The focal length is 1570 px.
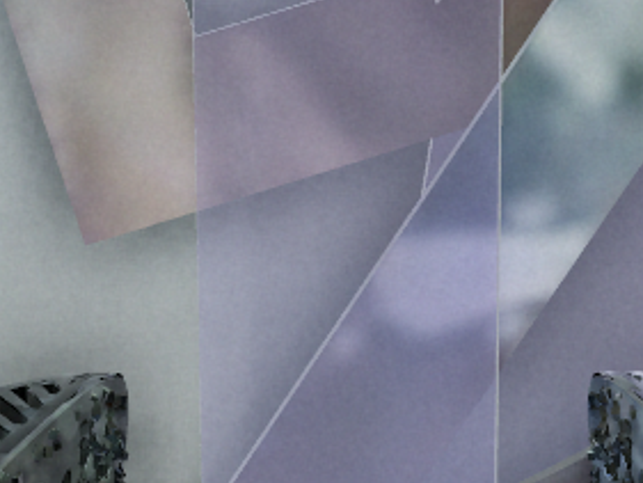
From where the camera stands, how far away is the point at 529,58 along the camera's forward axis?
5.67 inches

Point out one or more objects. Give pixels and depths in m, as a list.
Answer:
- purple straight ruler (397,37): 0.142 m

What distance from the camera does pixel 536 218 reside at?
148mm

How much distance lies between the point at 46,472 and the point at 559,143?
0.057 m

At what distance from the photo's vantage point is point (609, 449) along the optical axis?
131mm

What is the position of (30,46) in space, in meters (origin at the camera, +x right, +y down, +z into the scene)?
(-0.027, -0.018, 0.144)

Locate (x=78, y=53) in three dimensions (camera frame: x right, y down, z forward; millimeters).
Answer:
(-22, -17, 144)

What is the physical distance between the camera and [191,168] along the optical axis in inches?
5.79

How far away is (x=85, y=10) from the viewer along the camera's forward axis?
143 millimetres

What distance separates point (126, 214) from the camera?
148 mm

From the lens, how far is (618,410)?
0.129 m

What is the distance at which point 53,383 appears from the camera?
13.2 centimetres
